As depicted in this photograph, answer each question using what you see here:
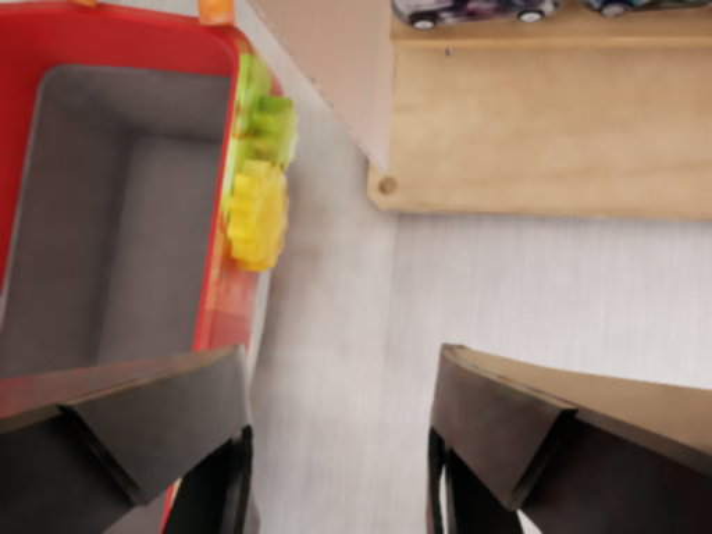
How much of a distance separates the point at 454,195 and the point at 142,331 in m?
0.154

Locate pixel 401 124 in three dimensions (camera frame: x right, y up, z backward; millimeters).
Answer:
(20, 62, -364)

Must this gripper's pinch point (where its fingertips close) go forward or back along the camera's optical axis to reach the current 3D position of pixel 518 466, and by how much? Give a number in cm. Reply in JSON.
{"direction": "back", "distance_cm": 5.1}

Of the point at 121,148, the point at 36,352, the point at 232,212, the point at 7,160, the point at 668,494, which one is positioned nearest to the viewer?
the point at 668,494

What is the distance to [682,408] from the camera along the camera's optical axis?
47mm

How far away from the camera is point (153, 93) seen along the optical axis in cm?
34.8

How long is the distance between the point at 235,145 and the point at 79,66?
0.327ft

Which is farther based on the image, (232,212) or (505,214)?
(505,214)

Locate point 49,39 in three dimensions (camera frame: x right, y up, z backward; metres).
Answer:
(-0.115, 0.085, -0.314)

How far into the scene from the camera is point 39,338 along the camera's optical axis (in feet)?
1.153

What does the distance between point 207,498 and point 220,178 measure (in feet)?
0.632

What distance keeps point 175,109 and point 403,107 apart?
0.322 feet

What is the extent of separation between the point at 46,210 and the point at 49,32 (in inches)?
3.00

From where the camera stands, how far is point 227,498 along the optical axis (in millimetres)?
96

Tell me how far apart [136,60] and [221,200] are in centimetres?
8.3

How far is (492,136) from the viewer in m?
0.355

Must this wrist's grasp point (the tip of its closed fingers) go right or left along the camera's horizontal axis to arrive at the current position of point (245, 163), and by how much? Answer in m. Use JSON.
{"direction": "left", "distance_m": 0.034}

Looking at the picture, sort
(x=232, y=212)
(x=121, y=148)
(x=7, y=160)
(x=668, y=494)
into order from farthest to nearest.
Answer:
(x=121, y=148), (x=7, y=160), (x=232, y=212), (x=668, y=494)

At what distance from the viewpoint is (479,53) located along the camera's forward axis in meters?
0.360

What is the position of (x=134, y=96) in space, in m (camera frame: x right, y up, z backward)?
(-0.094, 0.072, -0.355)

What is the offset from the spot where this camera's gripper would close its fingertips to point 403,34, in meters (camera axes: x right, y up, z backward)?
(0.021, 0.107, -0.221)

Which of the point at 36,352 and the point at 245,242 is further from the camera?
the point at 36,352

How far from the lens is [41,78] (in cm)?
33.8

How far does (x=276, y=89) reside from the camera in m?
0.306

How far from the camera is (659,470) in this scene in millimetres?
36

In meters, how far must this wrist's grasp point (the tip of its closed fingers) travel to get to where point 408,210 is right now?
0.260

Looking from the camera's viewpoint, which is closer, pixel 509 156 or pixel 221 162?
pixel 221 162
